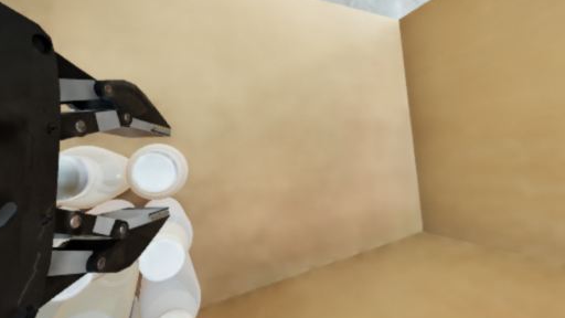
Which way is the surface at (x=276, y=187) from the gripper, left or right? right
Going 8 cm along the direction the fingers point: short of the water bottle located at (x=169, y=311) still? no
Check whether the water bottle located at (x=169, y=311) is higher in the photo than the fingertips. no
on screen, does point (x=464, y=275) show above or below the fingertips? below
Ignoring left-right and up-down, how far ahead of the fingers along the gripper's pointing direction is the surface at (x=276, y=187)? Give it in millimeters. around 305 mm
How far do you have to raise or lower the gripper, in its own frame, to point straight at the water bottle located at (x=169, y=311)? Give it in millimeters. 113 mm down
